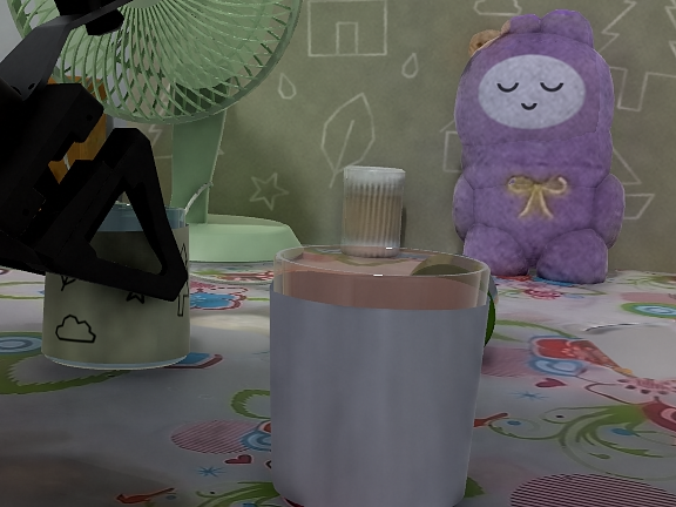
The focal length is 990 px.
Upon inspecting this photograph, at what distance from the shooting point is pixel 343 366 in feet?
0.95

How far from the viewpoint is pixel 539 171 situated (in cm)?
79.1

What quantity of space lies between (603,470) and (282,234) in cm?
51.5

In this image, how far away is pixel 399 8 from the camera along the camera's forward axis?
0.92 metres

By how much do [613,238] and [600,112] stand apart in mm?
104

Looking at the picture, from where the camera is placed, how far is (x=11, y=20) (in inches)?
39.75

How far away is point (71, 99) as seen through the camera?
1.245 ft

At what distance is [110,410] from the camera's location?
0.39 m

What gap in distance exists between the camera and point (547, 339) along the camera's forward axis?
0.57 m

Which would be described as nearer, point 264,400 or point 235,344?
point 264,400

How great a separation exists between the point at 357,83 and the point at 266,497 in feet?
2.19

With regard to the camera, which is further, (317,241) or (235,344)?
(317,241)

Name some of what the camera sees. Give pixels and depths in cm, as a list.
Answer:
- light green desk fan [224, 45]: 72.9 cm
- purple plush toy [534, 162]: 79.1 cm
- white cup [369, 403]: 28.9 cm

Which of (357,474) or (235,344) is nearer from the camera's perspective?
(357,474)

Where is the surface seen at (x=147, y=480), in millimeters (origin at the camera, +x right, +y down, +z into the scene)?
(-61, 73, 318)

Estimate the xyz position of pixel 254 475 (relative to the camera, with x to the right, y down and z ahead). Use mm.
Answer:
(-28, 74, 327)

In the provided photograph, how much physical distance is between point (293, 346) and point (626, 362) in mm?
281

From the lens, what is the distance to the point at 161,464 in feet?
1.10
